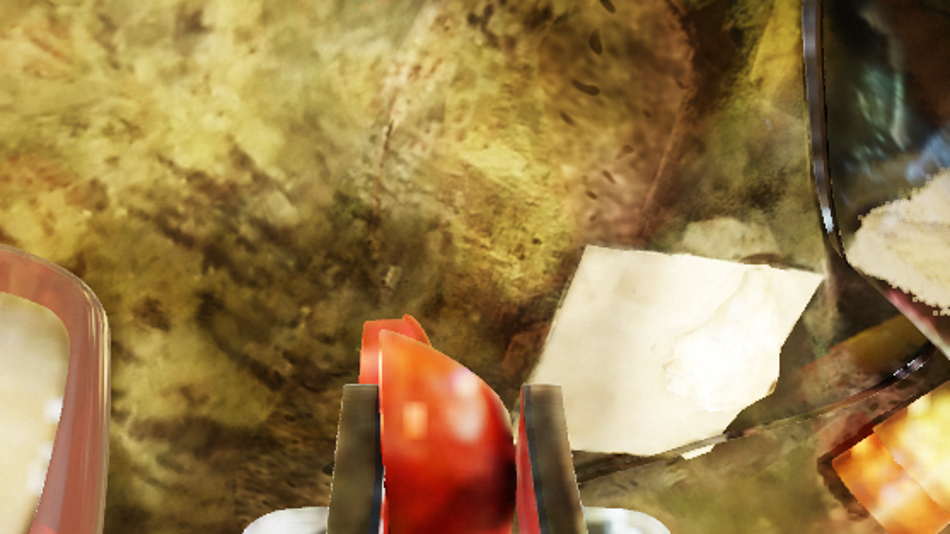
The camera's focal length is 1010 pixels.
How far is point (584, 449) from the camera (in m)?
0.665
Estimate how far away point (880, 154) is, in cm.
46.6
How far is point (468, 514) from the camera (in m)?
0.154
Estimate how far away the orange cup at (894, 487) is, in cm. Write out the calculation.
Actual size ≈ 3.4 cm
Endpoints: (868, 512), (909, 474)
Size in the image = √((909 − 868)² + (512 − 474)²) = 56 px
Depth = focal length × actual size / size in the image = 1010 × 3.4 / 56 = 61.3 cm
